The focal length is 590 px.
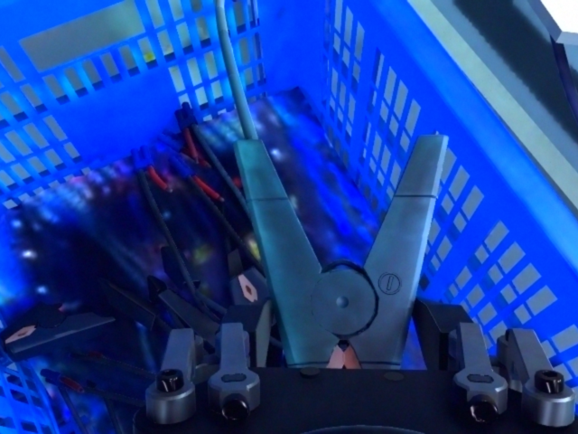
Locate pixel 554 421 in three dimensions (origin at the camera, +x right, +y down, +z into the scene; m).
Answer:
(0.052, 0.040, 0.113)

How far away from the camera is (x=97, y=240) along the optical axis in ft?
1.968

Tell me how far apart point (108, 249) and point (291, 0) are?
0.989 feet

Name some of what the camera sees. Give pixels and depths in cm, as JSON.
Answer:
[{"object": "cable clamp", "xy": [319, 295], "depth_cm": 21.8}]

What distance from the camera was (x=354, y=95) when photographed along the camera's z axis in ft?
1.783

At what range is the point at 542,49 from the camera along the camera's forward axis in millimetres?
1251

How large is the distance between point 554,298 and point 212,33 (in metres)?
0.800

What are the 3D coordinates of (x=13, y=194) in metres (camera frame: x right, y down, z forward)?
(-0.282, -0.023, 0.612)

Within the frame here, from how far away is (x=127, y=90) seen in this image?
56.3cm

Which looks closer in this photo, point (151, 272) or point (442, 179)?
point (151, 272)

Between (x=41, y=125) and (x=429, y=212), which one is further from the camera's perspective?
(x=41, y=125)

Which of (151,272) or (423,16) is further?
(423,16)

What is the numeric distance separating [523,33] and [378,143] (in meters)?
0.423

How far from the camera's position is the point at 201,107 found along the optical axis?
0.642 meters

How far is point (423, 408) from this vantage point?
12.4 centimetres

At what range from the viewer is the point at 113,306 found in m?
0.584

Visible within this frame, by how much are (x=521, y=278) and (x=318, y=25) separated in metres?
0.709

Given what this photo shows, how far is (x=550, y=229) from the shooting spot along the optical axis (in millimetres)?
356
